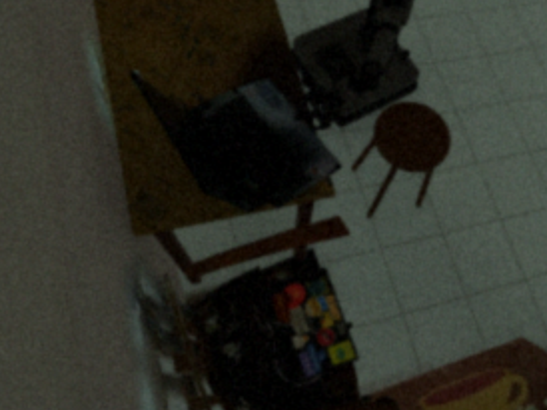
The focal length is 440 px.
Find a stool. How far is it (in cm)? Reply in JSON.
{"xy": [406, 149], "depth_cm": 169.2}
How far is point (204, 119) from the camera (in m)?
1.28
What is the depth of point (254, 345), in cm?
146.6
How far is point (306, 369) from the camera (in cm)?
142.6
